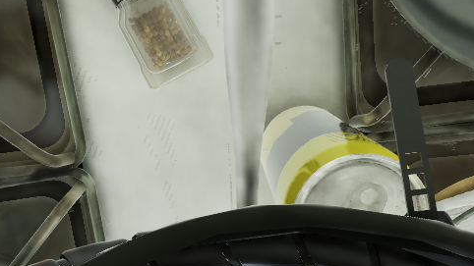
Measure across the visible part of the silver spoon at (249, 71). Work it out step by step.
Actual size ≈ 1.2 cm
Edge pixels: (226, 71), (271, 71)
Size in the image = 271 - 226 = 45 px
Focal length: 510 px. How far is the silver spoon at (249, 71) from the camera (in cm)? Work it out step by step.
Distance = focal length * actual size / size in the image = 510 * 1.2 / 45 = 13.6 cm
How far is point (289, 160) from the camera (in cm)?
22.1
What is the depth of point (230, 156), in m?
0.34
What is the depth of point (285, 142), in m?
0.25
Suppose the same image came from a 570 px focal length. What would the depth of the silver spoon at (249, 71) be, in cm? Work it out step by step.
Distance = focal length * actual size / size in the image = 570 * 1.2 / 45 = 15.2 cm
